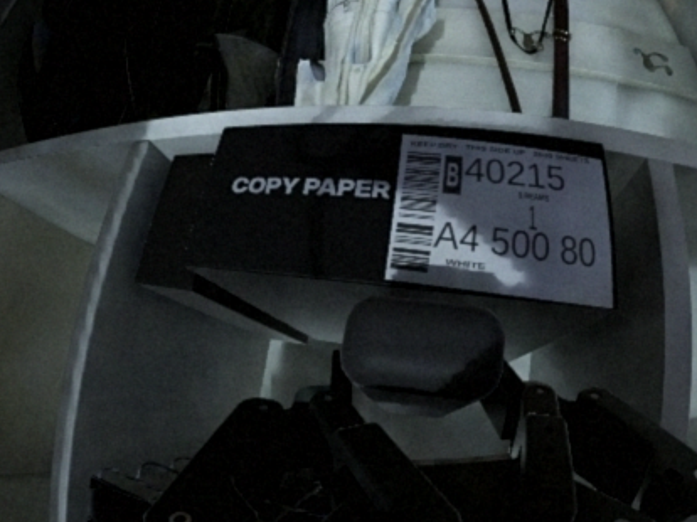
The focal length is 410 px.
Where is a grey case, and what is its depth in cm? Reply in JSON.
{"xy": [446, 376], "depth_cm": 11.1}
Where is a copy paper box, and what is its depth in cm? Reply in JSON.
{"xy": [445, 191], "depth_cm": 19.0}
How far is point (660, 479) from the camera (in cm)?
6.7
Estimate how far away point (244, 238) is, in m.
0.21
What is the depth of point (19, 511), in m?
0.34
